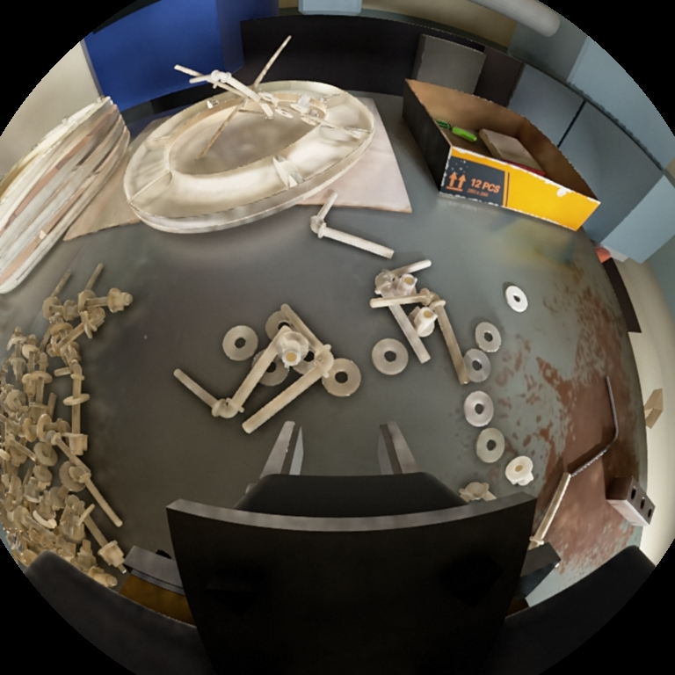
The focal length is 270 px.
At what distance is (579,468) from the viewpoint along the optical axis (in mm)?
170

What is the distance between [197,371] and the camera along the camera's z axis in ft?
0.643

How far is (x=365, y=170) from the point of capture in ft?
0.965

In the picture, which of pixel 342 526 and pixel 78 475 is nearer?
pixel 342 526

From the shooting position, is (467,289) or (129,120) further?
(129,120)

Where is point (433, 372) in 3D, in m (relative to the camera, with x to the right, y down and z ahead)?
(0.077, 0.028, 0.207)

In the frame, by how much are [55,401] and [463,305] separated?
1.419 feet

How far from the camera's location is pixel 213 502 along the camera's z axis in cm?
16.0

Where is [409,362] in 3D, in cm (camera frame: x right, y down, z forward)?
(5.7, 2.0, 20.9)

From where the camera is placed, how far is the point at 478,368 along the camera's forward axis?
0.210 metres

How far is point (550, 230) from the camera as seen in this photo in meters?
0.295

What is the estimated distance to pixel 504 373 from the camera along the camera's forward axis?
0.209 meters

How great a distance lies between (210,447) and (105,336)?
6.36 inches

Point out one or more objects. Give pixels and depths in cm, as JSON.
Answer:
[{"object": "beige plastic connector", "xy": [64, 426], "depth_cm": 15.2}]

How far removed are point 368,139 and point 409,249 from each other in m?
0.171

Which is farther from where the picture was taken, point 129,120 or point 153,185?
point 129,120

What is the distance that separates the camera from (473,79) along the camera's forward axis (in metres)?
0.747

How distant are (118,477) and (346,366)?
0.222 metres
